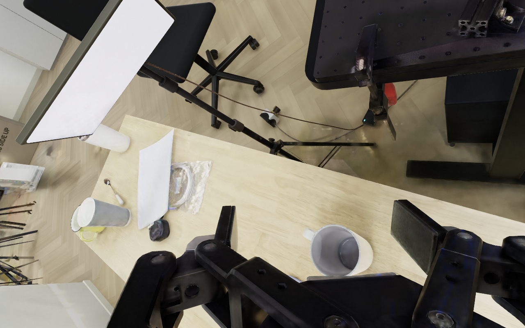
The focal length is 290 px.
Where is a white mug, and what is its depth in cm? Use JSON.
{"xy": [335, 248], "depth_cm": 56.1}
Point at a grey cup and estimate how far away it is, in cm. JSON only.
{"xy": [95, 212], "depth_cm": 86.3}
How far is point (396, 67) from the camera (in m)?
0.408
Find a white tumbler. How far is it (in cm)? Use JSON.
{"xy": [122, 142], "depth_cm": 108.3}
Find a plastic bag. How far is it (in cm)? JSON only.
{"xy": [186, 182], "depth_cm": 85.5}
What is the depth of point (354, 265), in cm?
55.2
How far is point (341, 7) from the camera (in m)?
0.489
